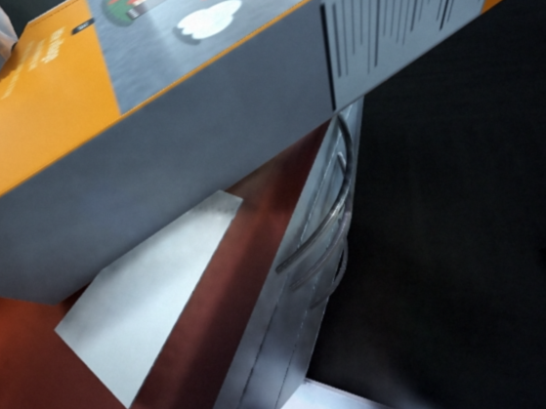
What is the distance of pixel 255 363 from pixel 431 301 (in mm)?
540

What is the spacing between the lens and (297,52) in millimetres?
72

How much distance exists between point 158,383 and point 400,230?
2.183 feet

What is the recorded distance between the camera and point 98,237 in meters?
0.08

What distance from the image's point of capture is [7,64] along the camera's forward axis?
0.461ft

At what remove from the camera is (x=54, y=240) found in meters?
0.07

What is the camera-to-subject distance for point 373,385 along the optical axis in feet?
1.62

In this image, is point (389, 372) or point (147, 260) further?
point (389, 372)

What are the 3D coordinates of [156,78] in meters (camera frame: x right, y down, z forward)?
(-0.035, -0.038, 0.063)

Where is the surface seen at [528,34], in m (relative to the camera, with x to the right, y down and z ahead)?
(0.909, -0.613, 0.848)

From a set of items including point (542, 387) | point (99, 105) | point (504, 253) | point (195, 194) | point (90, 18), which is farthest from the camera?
point (504, 253)

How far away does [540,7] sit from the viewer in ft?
2.95

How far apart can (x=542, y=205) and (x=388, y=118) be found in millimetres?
447

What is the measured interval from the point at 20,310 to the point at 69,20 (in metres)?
0.21

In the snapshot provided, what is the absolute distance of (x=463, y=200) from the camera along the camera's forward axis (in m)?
0.63

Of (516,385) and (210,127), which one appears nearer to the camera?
(210,127)

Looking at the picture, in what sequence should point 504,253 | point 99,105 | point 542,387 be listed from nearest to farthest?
1. point 99,105
2. point 542,387
3. point 504,253

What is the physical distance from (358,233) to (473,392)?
1.147ft

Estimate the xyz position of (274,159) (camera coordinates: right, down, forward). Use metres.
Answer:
(0.000, -0.021, 0.103)

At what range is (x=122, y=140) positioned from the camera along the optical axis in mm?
61

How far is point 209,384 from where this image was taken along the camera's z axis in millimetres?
88

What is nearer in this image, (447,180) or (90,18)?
(90,18)

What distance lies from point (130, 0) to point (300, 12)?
0.15 metres
